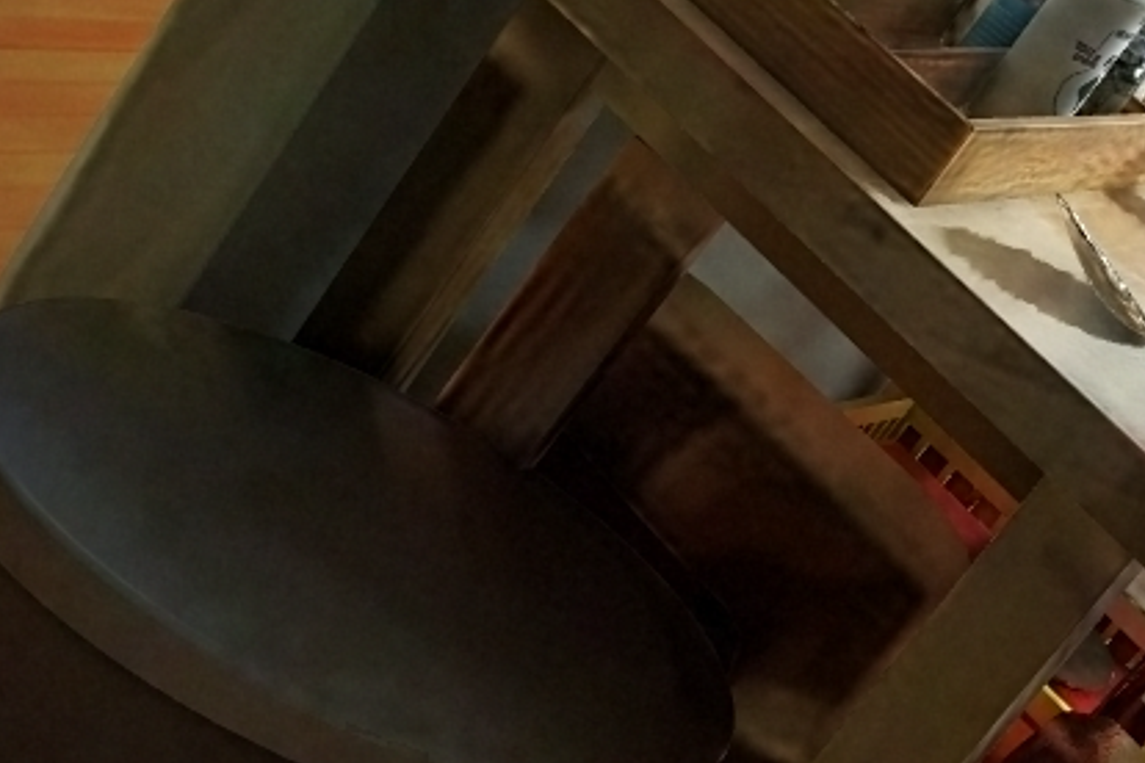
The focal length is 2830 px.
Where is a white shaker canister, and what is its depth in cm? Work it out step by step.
Position in the image: (1049, 51)
Opposite edges: (1026, 29), (1097, 83)
Apparent size = sqrt((1097 - 1026)**2 + (83 - 29)**2) = 89 px
Actual size ~ 4.9 cm
Distance = focal length * actual size / apparent size = 2830 * 4.9 / 89 = 155.8 cm
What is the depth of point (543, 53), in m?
1.569
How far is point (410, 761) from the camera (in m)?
1.335
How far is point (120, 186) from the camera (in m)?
1.605
